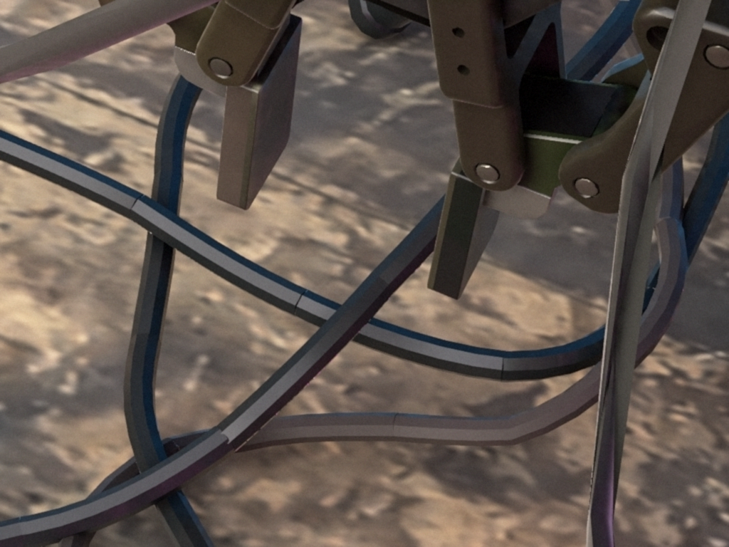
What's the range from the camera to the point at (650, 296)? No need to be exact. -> 30 in
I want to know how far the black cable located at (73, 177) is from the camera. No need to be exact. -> 30 in
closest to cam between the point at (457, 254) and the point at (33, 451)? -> the point at (457, 254)
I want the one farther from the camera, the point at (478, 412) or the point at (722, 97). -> the point at (478, 412)
